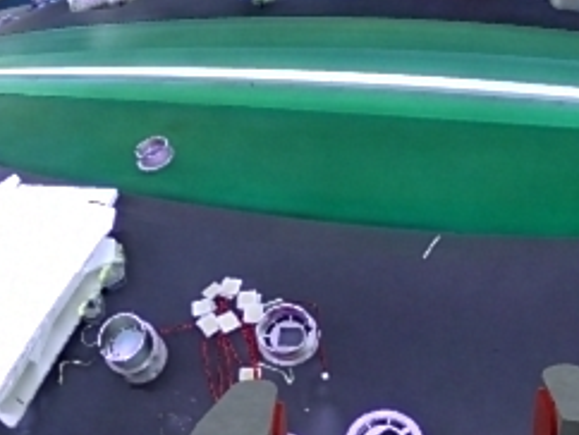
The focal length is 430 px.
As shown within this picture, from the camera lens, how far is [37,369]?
15.19 inches

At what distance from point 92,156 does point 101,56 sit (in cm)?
43.6

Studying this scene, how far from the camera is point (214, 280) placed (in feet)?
1.49

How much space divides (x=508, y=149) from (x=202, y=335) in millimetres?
439

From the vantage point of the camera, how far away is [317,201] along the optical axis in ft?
1.68

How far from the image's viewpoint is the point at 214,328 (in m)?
0.41

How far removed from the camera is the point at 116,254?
0.47 m

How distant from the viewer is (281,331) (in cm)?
40.2

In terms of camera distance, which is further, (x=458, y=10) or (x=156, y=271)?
(x=458, y=10)

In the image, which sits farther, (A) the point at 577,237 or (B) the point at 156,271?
(B) the point at 156,271

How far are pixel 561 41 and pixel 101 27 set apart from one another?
48.47 inches

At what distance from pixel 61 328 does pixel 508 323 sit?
1.464 feet

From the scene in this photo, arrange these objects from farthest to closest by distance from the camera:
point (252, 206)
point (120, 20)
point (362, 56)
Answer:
1. point (120, 20)
2. point (362, 56)
3. point (252, 206)

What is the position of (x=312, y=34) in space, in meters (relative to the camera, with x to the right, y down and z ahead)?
(0.040, -0.383, 0.850)

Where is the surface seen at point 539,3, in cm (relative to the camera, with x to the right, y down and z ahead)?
(61.4, -51.9, 84.0)

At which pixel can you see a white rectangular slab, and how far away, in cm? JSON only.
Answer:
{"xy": [53, 235], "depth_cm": 46.8}

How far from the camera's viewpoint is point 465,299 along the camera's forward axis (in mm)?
384

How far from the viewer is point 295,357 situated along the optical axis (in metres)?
0.37
